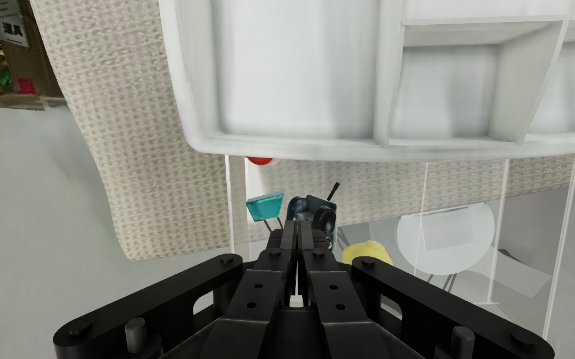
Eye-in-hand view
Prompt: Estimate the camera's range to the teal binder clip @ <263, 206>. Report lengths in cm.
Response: Depth: 21.7 cm.

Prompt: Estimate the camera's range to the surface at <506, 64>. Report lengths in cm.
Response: Depth: 13.9 cm.

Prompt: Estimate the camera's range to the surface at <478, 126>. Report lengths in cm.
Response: Depth: 15.3 cm.

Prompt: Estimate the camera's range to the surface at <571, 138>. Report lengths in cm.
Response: Depth: 13.2 cm.

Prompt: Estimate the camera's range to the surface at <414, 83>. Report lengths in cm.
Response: Depth: 15.0 cm.

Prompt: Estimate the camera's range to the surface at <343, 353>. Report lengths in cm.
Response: Depth: 6.0 cm.

